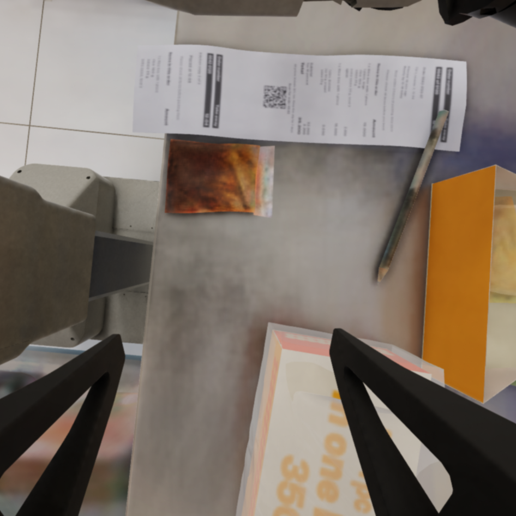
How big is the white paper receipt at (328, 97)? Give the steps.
Physical span ~ 29.8 cm
Edge pixels: (134, 86), (465, 106)
Span in the image = sqrt((465 - 134)**2 + (106 - 86)**2) = 332 px
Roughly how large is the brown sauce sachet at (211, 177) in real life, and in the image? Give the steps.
Physical span ~ 9.5 cm
Edge pixels: (167, 175), (273, 181)
Span in the image = sqrt((273 - 167)**2 + (181 - 175)**2) = 106 px
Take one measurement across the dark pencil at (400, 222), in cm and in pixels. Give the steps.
Physical span ~ 16.6 cm
Edge pixels: (377, 285), (444, 109)
Span in the image = sqrt((444 - 377)**2 + (285 - 109)**2) = 188 px
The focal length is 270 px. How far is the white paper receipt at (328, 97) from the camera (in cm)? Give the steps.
Distance from the camera = focal length * physical span / span in the image = 270 * 29.8 / 332 = 24.2 cm
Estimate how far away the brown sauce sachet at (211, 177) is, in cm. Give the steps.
Distance from the camera = focal length * physical span / span in the image = 270 * 9.5 / 106 = 24.2 cm
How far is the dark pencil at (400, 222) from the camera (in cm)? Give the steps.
Distance from the camera = focal length * physical span / span in the image = 270 * 16.6 / 188 = 23.8 cm
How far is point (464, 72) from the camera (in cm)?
24.6
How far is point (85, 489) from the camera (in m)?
0.089
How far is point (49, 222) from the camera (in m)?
0.316
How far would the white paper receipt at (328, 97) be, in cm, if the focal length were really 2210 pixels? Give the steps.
Distance from the camera = focal length * physical span / span in the image = 2210 * 29.8 / 332 = 198.4 cm
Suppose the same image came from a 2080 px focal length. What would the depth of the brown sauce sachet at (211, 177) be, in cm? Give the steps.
Distance from the camera = focal length * physical span / span in the image = 2080 * 9.5 / 106 = 186.4 cm
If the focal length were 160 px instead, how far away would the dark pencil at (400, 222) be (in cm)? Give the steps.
Distance from the camera = focal length * physical span / span in the image = 160 * 16.6 / 188 = 14.1 cm
